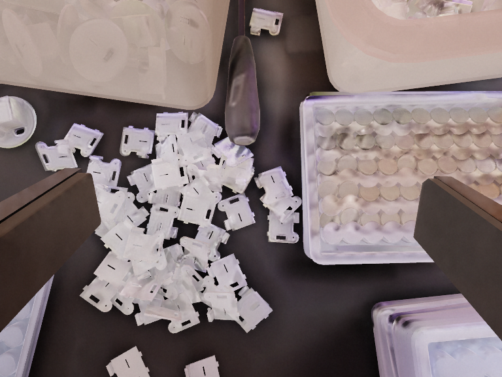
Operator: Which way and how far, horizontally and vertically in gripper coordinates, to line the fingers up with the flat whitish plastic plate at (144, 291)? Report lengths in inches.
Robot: left: 2.4 inches, down: 3.4 inches
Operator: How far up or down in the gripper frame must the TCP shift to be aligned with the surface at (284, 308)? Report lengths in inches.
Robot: down: 4.1 inches
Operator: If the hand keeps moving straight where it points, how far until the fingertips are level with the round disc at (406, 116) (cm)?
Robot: 11.9 centimeters
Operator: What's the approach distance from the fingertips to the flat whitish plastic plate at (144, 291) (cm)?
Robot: 6.6 centimeters
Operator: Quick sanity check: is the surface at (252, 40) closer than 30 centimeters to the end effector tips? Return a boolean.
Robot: true
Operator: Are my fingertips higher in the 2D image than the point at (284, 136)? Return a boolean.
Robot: false
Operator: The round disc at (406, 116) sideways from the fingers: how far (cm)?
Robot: right: 8.9 centimeters
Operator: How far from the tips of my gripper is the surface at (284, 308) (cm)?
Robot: 12.9 centimeters
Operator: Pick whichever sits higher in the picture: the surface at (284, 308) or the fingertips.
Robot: the fingertips
